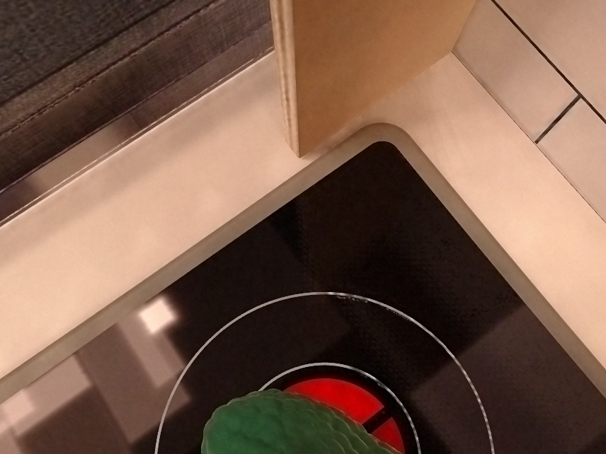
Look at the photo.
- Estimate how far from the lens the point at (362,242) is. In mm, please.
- 185 millimetres.
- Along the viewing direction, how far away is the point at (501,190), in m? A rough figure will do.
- 0.19 metres.
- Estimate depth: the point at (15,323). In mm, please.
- 182 millimetres.
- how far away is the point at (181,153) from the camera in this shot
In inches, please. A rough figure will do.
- 8 inches.
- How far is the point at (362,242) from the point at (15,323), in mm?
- 123 millimetres.
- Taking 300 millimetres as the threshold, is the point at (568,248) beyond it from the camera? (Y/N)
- N.
